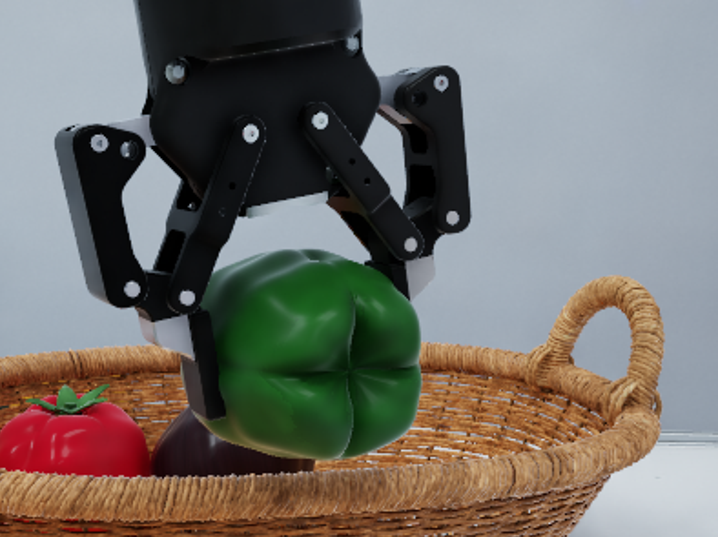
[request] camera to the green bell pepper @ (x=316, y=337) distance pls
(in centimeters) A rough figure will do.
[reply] about 40 cm
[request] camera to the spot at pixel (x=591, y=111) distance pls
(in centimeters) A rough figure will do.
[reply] about 111 cm
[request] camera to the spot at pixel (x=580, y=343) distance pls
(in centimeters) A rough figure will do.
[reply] about 114 cm
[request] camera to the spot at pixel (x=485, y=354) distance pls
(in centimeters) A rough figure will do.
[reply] about 74 cm
